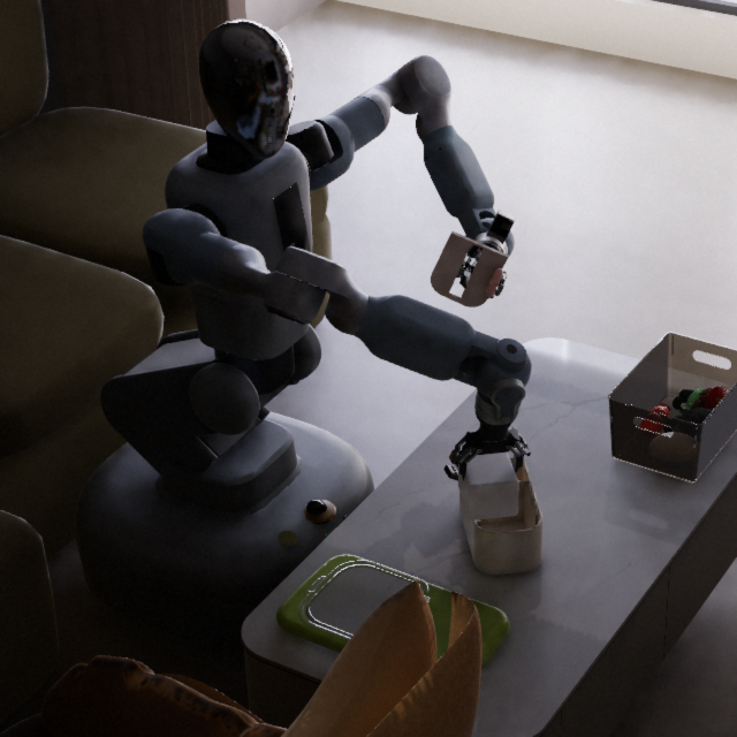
Tell me how far into the scene the slotted plate at pixel x=441, y=276 sits, measured from the camera. Measure in m. Use a full sentence.
The distance from the camera to the slotted plate at pixel x=441, y=276 is 3.53 metres.

Is distance camera to point x=517, y=397 smaller than 2 metres? Return a boolean.
False

Camera-to-smoky grey storage box at pixel x=677, y=455 range? Measure in m. Use a full sentence.
From where the picture was taken, the smoky grey storage box at pixel x=677, y=455 is about 3.61 metres away.

Tell me the distance from the viewpoint to point x=285, y=339. Measure in m. Use a full sentence.
The distance from the camera to point x=285, y=339 is 3.57 metres.

From the slotted plate at pixel x=441, y=276, how far is the smoky grey storage box at pixel x=677, y=455? Measure in m. Use a full sentence.
Measured point to point, the slotted plate at pixel x=441, y=276 and the smoky grey storage box at pixel x=677, y=455 are 0.57 metres apart.

